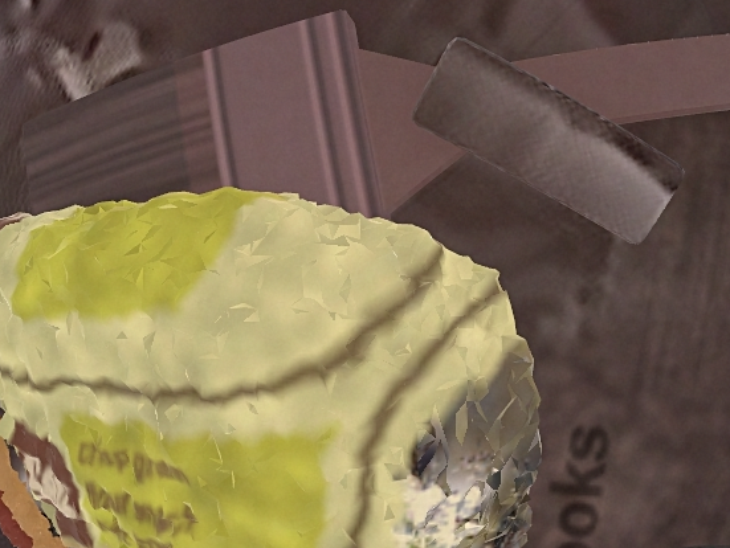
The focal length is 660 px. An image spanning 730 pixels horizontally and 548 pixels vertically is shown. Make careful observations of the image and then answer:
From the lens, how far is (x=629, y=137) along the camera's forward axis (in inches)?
6.21

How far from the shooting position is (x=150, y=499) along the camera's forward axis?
0.511ft

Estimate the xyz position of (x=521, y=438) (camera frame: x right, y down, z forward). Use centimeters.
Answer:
(3.7, 4.0, 15.1)

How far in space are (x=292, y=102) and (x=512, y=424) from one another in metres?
0.106

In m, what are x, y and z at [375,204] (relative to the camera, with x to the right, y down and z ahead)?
(0.003, -0.019, 0.178)

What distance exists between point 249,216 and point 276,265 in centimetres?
1.3

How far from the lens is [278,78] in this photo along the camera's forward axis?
18.3 cm

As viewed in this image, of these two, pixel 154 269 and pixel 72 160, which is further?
pixel 72 160

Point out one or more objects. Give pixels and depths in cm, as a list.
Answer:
- yellow snack packet (212, 438): 14.3 cm
- small rectangular bar (637, 187): 16.1 cm

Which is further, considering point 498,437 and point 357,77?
point 357,77

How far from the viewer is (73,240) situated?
0.152 m

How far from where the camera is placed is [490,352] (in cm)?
15.0

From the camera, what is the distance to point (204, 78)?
18.8cm

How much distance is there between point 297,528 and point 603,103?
134 mm

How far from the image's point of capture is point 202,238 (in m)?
0.145

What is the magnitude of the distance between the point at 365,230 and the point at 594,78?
77 mm

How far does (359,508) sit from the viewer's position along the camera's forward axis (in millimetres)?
142
